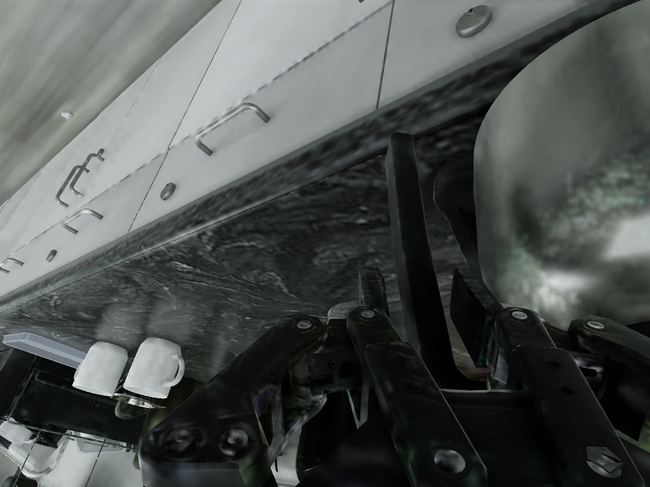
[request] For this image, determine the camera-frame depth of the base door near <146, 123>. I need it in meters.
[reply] 0.843 metres
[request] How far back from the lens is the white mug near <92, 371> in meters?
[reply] 0.831 metres
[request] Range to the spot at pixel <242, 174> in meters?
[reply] 0.426 metres
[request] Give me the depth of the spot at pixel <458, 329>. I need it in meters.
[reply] 0.159 metres
